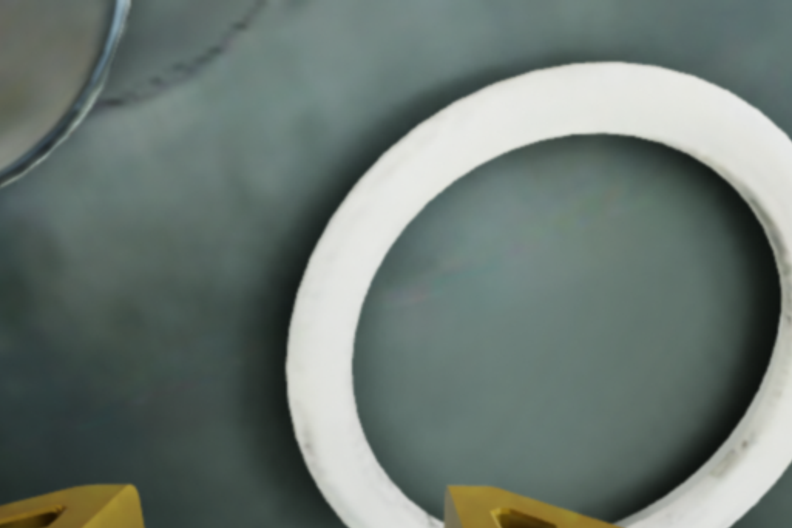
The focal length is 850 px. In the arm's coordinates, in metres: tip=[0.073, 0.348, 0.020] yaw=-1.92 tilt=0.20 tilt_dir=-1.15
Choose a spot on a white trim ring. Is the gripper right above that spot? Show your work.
White trim ring: pixel (555, 93)
Going straight down, the gripper lands at: (276, 361)
Error right in the picture ≈ 0.039 m
Error up in the picture ≈ 0.042 m
Picture right, in the arm's axes = (cos(yaw), sin(yaw)) = (cos(-1.92), sin(-1.92)) = (-0.342, -0.940)
Picture up, in the arm's axes = (-sin(yaw), cos(yaw)) = (0.940, -0.342)
Move = error right × picture right + error up × picture up = 0.039 × (-0.342, -0.940) + 0.042 × (0.940, -0.342) = (0.026, -0.051) m
Goal = tip + move = (0.073, 0.348) + (0.026, -0.051) = (0.099, 0.297) m
Distance to move = √(0.026² + (-0.051)²) = 0.057 m
Lined up (within 0.02 m)? 0.057 ≥ 0.02, so no
